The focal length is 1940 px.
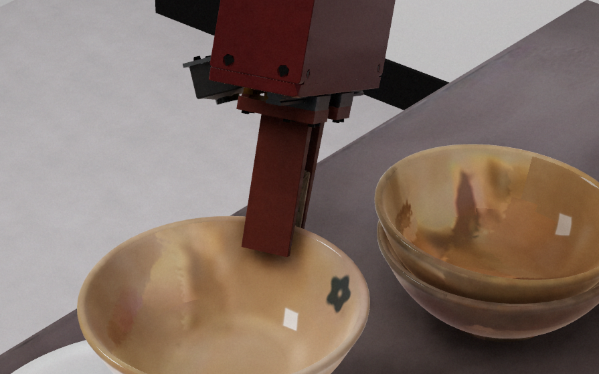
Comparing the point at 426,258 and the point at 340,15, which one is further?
the point at 426,258

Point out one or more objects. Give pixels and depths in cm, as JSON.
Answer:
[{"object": "brown bowl", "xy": [521, 317], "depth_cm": 95.1}]

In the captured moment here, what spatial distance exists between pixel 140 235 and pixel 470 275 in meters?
0.161

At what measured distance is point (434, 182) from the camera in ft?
3.402

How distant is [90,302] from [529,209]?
0.276m

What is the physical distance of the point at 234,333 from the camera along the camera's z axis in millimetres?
918

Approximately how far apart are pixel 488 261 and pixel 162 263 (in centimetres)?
19.3

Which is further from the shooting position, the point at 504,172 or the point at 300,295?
the point at 504,172

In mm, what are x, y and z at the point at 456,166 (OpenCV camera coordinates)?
(85, -11, 1043)

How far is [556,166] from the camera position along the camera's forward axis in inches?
40.91

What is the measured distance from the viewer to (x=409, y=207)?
1022 mm

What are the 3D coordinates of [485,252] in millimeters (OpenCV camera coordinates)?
(99, 35, 1029)

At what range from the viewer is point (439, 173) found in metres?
1.039

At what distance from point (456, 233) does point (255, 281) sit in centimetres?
15.2

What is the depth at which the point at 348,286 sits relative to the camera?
0.894m

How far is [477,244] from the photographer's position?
1.034 meters

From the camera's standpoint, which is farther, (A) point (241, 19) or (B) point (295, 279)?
(B) point (295, 279)

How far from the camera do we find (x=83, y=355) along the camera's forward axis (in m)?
0.963
